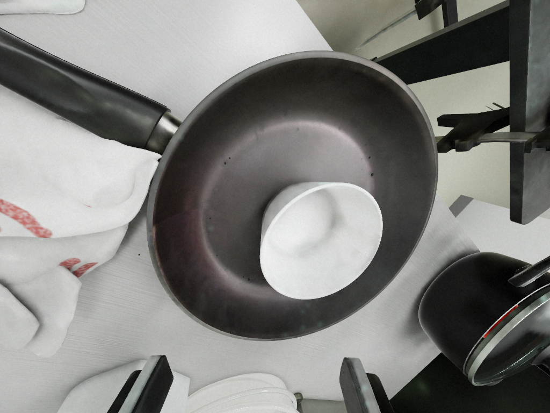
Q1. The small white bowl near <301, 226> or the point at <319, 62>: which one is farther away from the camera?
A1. small white bowl near <301, 226>

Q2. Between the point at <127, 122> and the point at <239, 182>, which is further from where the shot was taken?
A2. point at <239, 182>

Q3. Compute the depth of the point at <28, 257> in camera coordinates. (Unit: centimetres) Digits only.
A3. 13.9

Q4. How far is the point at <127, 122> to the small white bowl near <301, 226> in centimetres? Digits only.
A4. 19.3

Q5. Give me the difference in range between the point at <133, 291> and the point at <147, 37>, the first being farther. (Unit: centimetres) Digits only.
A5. 7.6

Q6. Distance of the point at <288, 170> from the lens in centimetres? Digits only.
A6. 21.4

